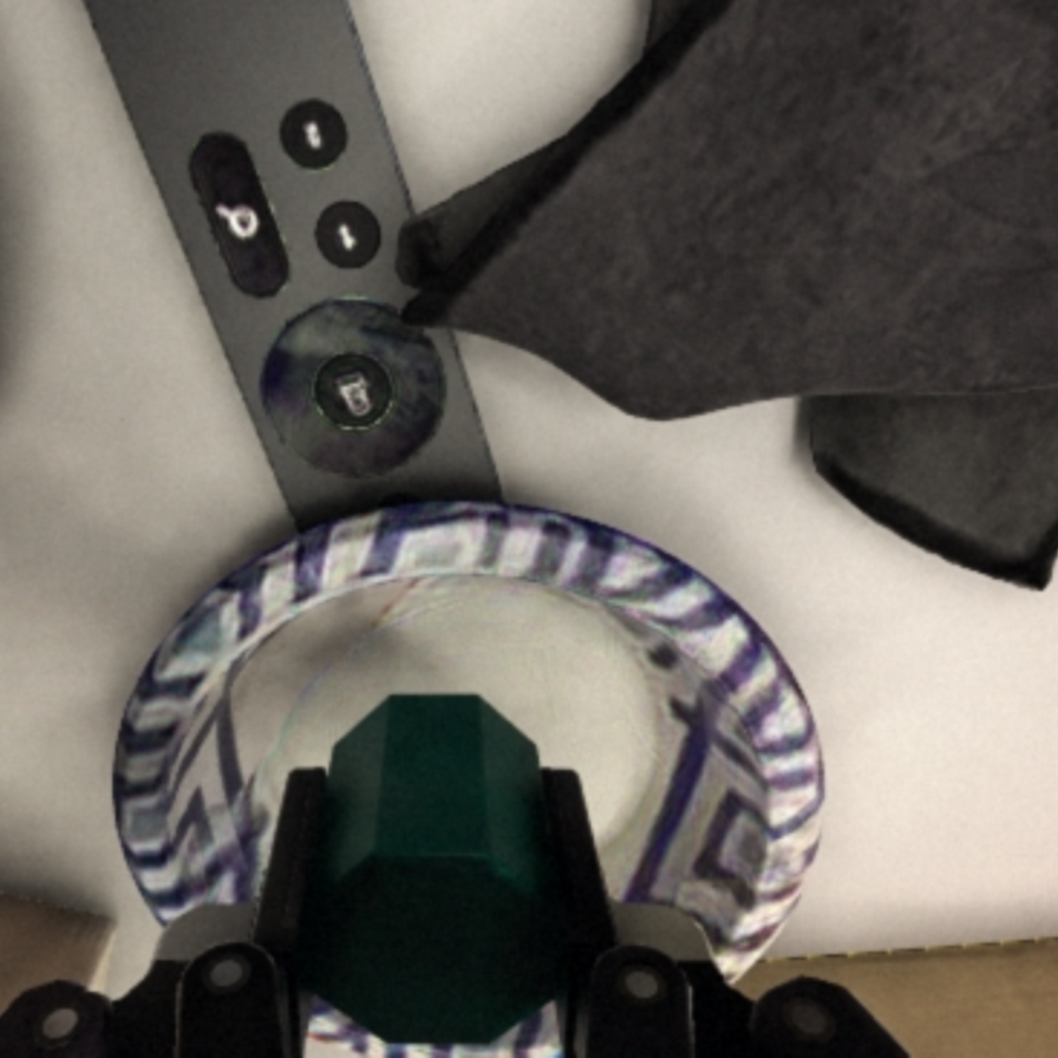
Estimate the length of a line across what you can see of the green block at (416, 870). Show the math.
Physical size ≈ 3.5 cm
Edges: (314, 870), (552, 870)
Apparent size = 552 - 314 = 238 px
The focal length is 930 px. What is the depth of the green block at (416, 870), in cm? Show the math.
Depth = focal length · physical size / apparent size = 930 · 3.5 / 238 = 13.7 cm
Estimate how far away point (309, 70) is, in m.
0.169
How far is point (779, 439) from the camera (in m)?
0.201
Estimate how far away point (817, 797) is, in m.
0.193
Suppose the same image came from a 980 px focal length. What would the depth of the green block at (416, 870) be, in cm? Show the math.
Depth = focal length · physical size / apparent size = 980 · 3.5 / 238 = 14.4 cm
